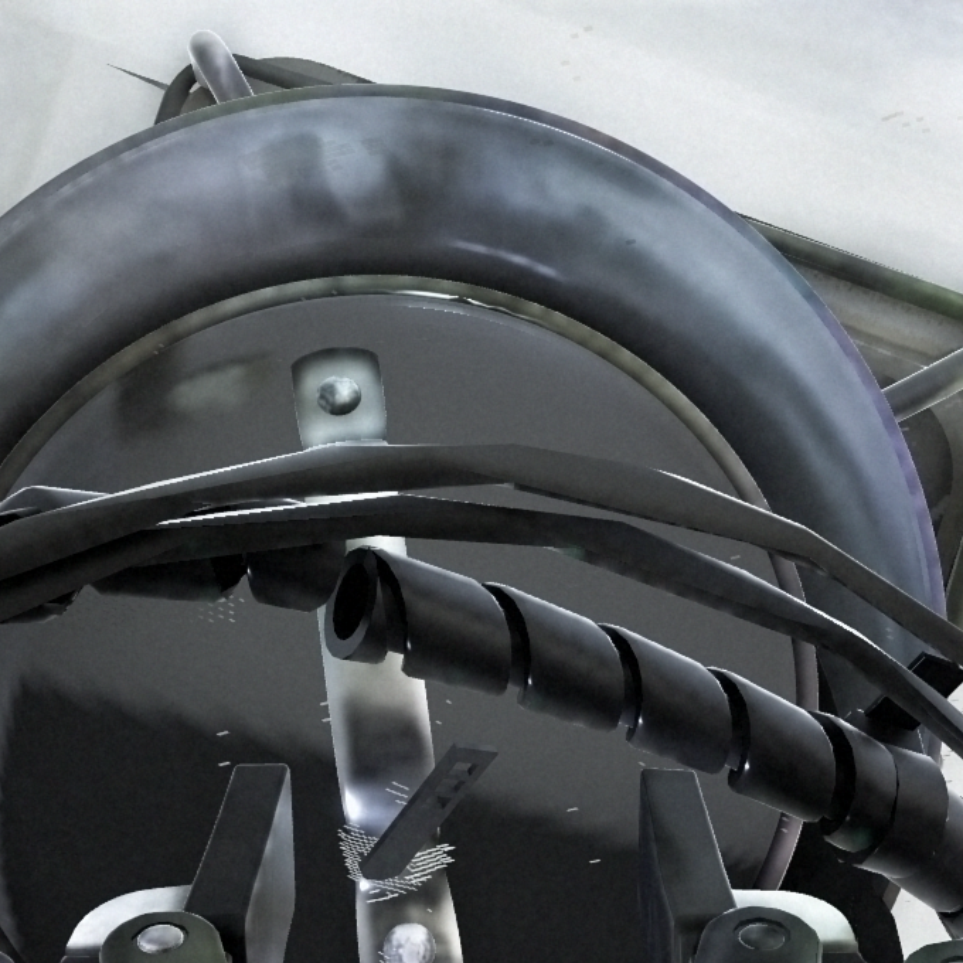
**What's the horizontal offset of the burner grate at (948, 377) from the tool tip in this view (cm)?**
right by 10.3

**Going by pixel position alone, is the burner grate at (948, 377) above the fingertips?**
yes

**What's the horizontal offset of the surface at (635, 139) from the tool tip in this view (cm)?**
right by 3.8

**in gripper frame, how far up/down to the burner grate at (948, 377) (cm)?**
up by 2.8

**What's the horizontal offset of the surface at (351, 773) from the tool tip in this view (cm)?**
left by 1.8

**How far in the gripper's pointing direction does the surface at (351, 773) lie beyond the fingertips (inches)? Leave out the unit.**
1.4

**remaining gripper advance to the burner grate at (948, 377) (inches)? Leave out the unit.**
5.7

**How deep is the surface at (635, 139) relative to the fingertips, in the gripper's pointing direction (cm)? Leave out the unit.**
19.9

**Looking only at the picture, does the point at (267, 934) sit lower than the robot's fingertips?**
yes

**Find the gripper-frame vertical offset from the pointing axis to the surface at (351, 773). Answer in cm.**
down by 1.1

